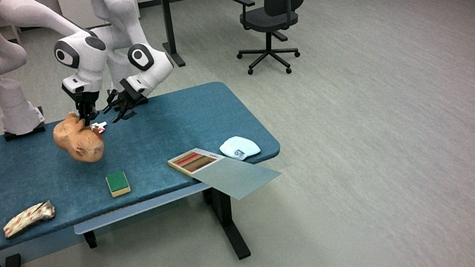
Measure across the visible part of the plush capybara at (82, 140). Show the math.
True span ≈ 21.0 cm
Opposite edges: (57, 124), (102, 154)
Span in pixels = √((102 - 57)² + (154 - 124)²) = 54 px
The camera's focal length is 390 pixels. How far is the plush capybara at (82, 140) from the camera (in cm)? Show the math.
Distance = focal length · true span / span in pixels = 390 · 21.0 / 54 = 151.7 cm
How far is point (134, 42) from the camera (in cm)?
161.1
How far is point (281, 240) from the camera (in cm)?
217.5
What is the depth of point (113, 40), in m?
1.766
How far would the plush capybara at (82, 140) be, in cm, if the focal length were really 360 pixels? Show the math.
Distance = focal length · true span / span in pixels = 360 · 21.0 / 54 = 140.0 cm
